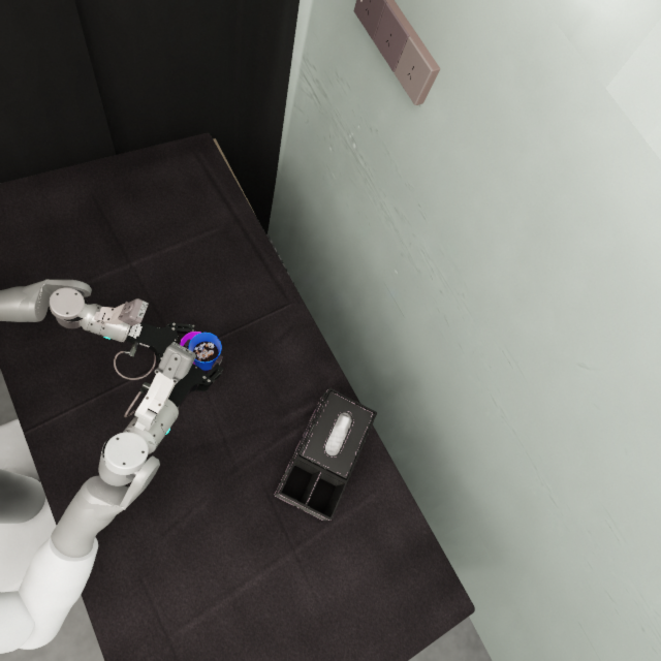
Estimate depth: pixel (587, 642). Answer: 125.1 cm
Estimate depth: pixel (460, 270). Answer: 113.4 cm
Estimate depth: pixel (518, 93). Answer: 82.1 cm
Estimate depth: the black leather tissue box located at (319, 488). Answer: 118.3 cm
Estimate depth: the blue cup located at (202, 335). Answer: 97.0 cm
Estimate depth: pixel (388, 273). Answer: 142.6 cm
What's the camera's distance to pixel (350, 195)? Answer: 145.1 cm
